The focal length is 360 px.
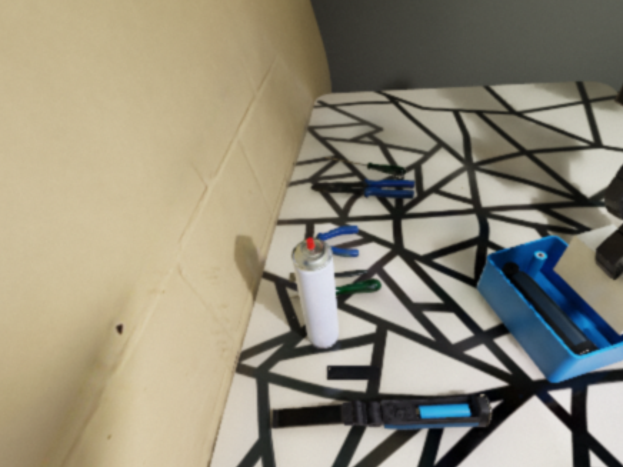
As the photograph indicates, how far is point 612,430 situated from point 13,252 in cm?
71.2

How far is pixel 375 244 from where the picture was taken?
74.1 cm

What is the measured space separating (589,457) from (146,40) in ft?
2.62

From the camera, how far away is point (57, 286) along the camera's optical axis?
1.056 feet

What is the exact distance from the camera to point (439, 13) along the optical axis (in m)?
2.05

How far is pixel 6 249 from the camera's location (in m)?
0.29

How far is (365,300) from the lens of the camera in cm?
64.9

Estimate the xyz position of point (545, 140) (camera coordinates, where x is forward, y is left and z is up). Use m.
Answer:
(0.935, -0.589, 0.235)

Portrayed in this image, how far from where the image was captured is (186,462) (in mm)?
447

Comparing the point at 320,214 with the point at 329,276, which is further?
the point at 320,214

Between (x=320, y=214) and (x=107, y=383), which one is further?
(x=320, y=214)

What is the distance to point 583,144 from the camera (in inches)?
35.72

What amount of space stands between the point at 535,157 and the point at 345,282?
1.931 feet

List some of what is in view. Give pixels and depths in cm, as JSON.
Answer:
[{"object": "white spray can", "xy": [309, 264], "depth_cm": 44.2}, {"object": "work light", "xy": [323, 416], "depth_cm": 50.0}, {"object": "blue handled pliers", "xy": [380, 189], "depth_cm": 83.5}]

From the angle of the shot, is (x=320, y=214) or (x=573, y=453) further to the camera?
(x=320, y=214)

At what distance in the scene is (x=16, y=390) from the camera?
27.7cm

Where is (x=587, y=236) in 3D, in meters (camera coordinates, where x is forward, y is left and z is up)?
(0.485, -0.360, -0.004)

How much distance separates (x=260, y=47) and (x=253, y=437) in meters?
0.83
